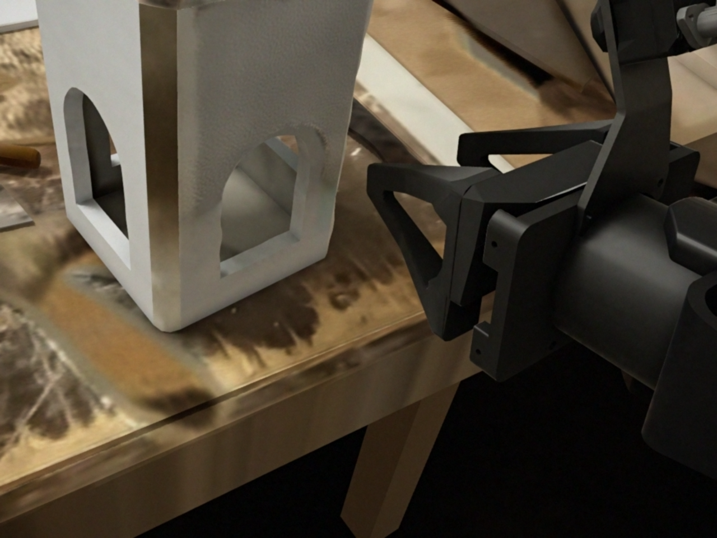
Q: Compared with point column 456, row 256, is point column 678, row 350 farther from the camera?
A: Nope
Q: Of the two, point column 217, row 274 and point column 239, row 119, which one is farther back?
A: Point column 217, row 274
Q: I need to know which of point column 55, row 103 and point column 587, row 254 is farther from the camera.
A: Point column 55, row 103
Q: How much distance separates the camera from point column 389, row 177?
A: 31.2 cm
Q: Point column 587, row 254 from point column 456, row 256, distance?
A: 4.4 cm
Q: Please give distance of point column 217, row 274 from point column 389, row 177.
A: 9.2 cm
